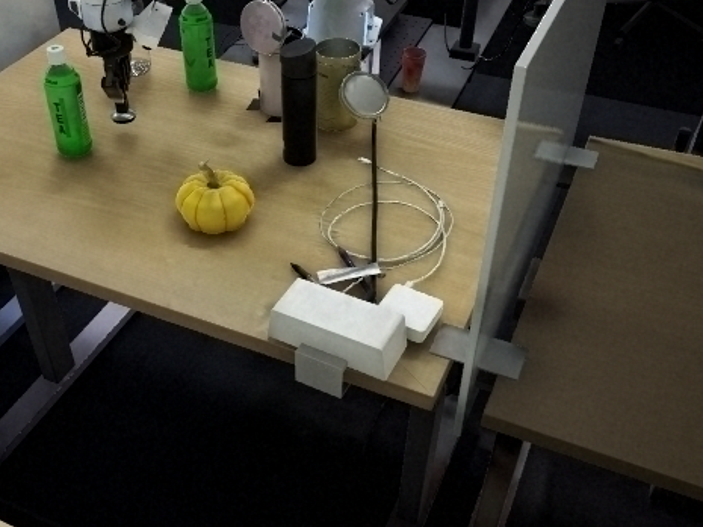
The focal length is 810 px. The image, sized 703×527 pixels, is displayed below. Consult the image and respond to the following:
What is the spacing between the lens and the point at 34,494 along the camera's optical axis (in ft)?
6.146

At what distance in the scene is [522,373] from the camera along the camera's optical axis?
44.57 inches

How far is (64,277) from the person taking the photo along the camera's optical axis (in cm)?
125.9

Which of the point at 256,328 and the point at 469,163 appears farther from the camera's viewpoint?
the point at 469,163

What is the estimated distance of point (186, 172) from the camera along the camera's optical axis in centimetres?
147.9

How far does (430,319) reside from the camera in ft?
3.804

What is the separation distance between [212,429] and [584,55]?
1270 millimetres

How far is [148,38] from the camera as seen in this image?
138.9 centimetres

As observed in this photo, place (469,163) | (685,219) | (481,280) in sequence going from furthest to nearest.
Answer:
(469,163) > (685,219) > (481,280)

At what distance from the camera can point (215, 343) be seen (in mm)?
2281

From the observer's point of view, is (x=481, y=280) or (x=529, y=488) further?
(x=529, y=488)

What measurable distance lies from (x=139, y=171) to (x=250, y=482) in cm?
85.1

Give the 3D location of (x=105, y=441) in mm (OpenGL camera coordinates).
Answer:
(-629, -456, -2002)

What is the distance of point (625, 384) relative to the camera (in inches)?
44.31

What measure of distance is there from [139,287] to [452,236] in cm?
51.8

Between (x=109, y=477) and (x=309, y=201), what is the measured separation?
0.959 meters

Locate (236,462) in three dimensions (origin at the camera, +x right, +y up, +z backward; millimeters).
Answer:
(-286, -497, -1973)
